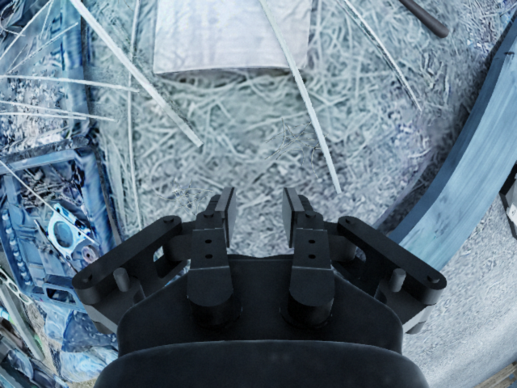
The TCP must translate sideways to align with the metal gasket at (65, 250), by 13 inches to the left.
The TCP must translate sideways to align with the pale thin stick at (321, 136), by 3 inches to the right.
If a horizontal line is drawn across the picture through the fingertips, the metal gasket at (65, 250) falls below it.
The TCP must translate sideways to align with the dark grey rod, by 9 inches to the right.
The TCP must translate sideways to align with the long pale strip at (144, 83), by 5 inches to the left.
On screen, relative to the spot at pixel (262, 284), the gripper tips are higher.
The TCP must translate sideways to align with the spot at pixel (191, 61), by 3 inches to the left.
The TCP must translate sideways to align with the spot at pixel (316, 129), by 3 inches to the right.
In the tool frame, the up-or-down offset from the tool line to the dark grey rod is 9 inches up.
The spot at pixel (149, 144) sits 9 inches from the gripper's fingertips.
